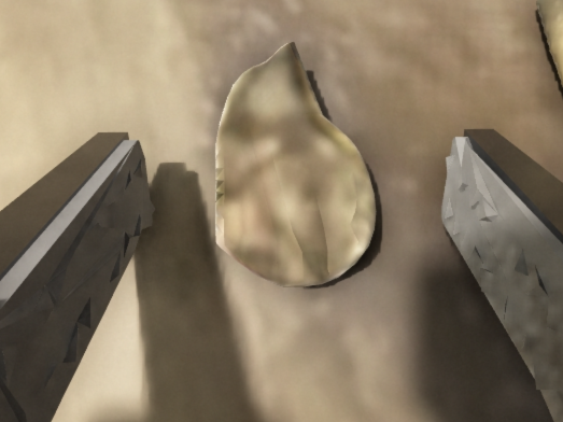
pixel [187, 185] distance (gripper tips)	0.022 meters
pixel [502, 108] left-right offset from the gripper axis	right: 0.040 meters
pixel [383, 168] distance (gripper tips)	0.020 meters
pixel [502, 108] range from camera	0.087 meters
